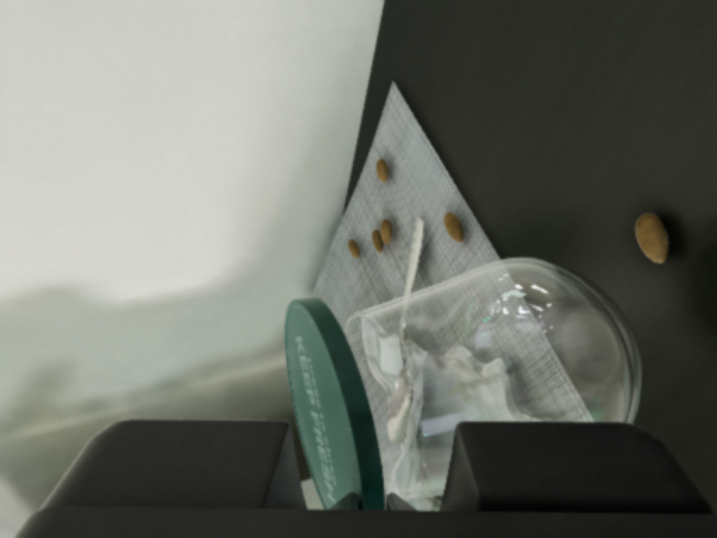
Input: How far is the almond at column 644, row 229 from the round green disc at column 312, row 329, in inches? Format: JSON
Output: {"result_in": 5.1}
Input: How far into the scene is the spoon at column 413, row 258, counting from the camera, in inches? Format: JSON
Output: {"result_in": 13.7}
Input: How far are the spot at column 308, row 217 and the spoon at column 413, row 258 from each other, in inches? Format: JSON
Output: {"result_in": 6.7}
